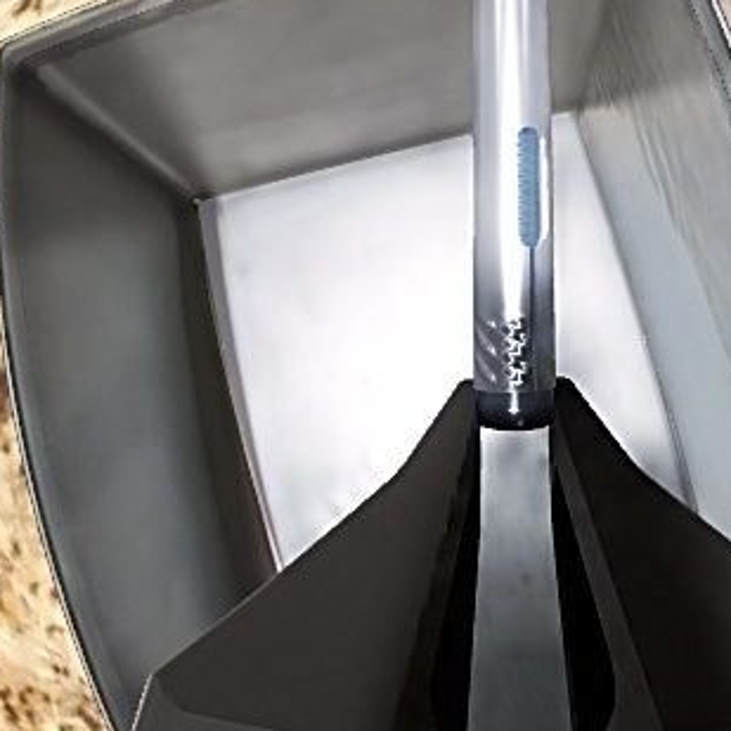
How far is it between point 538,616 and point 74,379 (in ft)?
0.597

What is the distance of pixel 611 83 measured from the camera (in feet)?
0.656

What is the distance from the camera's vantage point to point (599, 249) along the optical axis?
244 millimetres

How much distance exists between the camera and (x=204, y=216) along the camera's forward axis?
0.279m

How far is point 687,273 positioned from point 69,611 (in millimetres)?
191

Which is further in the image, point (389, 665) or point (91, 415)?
point (91, 415)

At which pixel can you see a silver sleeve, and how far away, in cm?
(509, 86), 9.0 cm

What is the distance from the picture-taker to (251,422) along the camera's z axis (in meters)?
0.271

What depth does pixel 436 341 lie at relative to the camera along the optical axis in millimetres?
256

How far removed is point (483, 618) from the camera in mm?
249

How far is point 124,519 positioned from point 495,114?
0.149m

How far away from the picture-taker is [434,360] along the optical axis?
0.256 metres

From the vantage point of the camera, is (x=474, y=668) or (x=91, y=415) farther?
(x=474, y=668)

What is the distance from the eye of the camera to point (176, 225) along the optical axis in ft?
0.854

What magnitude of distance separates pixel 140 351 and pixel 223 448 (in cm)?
5.6

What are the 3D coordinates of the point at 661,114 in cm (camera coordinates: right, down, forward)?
(8.3, -6.9, 16.6)

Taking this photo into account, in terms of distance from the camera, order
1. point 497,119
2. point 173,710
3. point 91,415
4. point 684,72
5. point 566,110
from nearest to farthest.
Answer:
point 173,710 < point 497,119 < point 684,72 < point 91,415 < point 566,110

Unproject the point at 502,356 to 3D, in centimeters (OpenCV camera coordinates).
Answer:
(1.9, -0.1, 9.5)
